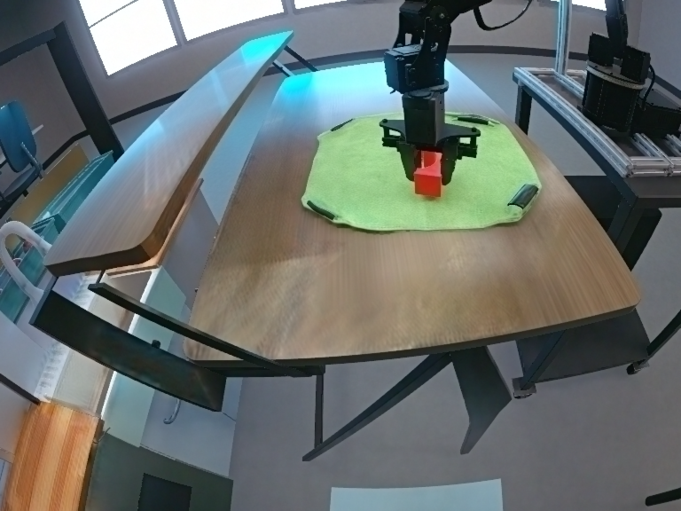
How do point <278, 137> and point <366, 349> compare, which is closer to the camera?
point <366, 349>

Given point <356, 176> and point <632, 243>, return the one closer to the camera.
point <356, 176>

From the viewpoint of this shot, is point <442, 276> under 0.16m away? (yes/no)
no

I'd like to know the distance between point <465, 117> and point <366, 349>. Round it.
0.40m

distance camera point <203, 334>
Round it.
0.22m

Point <465, 117> is how far from the camera? Round it.
0.46m

dist point <356, 176> to point <203, 334>? Round it.
0.27m

